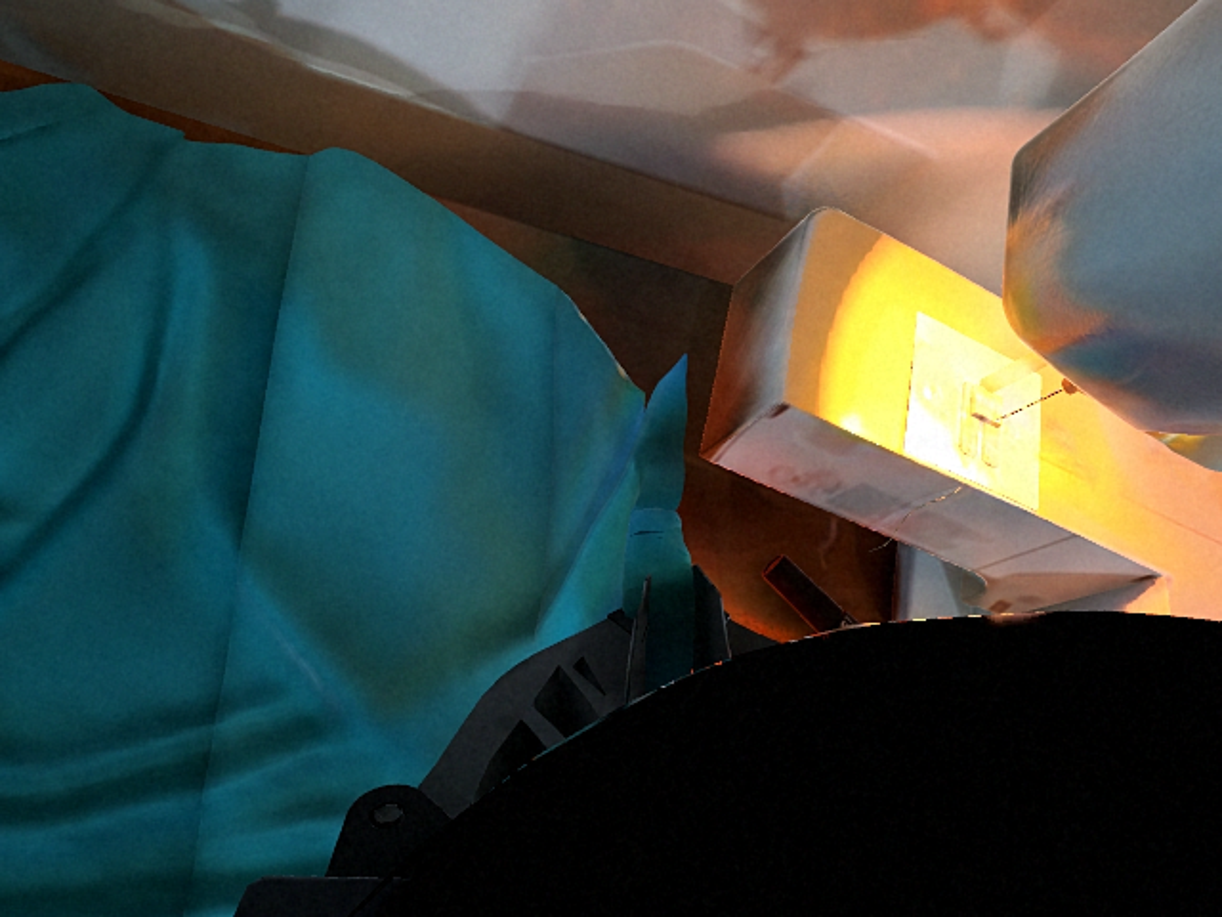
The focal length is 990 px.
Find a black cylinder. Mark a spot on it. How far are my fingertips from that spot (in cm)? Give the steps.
Where the fingertips would meet: at (653, 585), depth ≈ 15.3 cm
Black cylinder: at (812, 608), depth ≈ 39.3 cm
Ahead = object depth − fingertip depth = 39.3 − 15.3 = 24.0 cm
Right of the fingertips ≈ 7.3 cm
Down from the fingertips ≈ 4.0 cm
Distance = √(ahead² + right² + down²) = √(24.0² + 7.3² + 4.0²) = 25.4 cm
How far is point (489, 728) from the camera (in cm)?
10.7
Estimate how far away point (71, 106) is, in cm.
33.4
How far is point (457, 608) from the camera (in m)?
0.273
